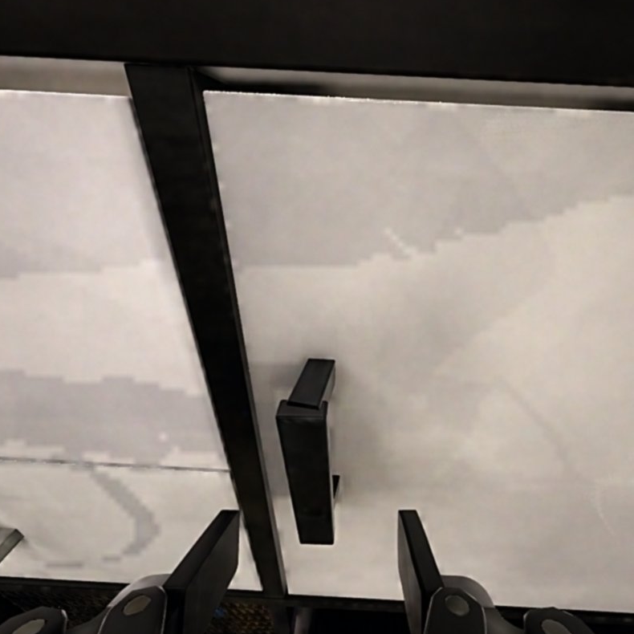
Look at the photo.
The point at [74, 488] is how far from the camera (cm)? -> 19.2
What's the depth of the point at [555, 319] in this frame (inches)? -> 3.6
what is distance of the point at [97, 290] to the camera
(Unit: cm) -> 11.5
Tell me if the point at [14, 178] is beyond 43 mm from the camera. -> Yes
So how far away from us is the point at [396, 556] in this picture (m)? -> 0.196
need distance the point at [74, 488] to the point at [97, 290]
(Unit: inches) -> 5.8
